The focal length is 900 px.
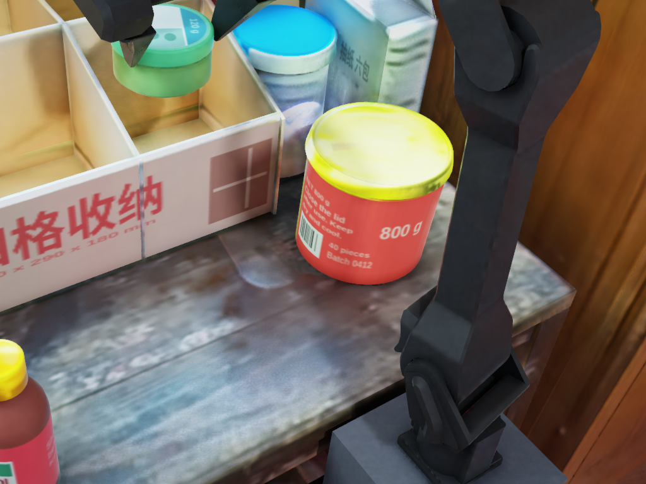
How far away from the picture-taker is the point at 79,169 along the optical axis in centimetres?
92.2

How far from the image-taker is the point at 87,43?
0.869 m

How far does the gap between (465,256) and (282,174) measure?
0.416m

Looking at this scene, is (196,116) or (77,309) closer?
(77,309)

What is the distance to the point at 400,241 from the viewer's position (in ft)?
2.796

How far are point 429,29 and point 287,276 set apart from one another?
11.15 inches

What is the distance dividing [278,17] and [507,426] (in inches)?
18.76

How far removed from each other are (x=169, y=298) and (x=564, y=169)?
1.489ft

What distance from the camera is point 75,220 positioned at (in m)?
0.795

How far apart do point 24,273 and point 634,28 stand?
1.995 feet

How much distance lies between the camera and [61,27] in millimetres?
842

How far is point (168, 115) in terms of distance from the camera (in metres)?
0.985

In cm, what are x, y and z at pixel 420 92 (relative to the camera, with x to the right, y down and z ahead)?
(10.2, -15.8, 94.8)

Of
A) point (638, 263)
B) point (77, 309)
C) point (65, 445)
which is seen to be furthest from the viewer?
point (638, 263)

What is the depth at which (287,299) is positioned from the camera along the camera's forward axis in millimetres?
859

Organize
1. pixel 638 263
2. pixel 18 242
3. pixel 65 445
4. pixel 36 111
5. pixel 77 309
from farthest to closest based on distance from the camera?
pixel 638 263 → pixel 36 111 → pixel 77 309 → pixel 18 242 → pixel 65 445

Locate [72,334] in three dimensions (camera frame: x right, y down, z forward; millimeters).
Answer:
(-222, 82, 799)

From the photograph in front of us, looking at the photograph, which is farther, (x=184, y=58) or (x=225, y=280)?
(x=225, y=280)

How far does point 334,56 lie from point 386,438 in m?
0.398

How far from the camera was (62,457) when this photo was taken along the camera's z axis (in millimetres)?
704

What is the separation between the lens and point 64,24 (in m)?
0.839

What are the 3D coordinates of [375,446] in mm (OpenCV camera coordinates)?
(44, 170, 747)

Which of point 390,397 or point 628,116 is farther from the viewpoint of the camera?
point 628,116
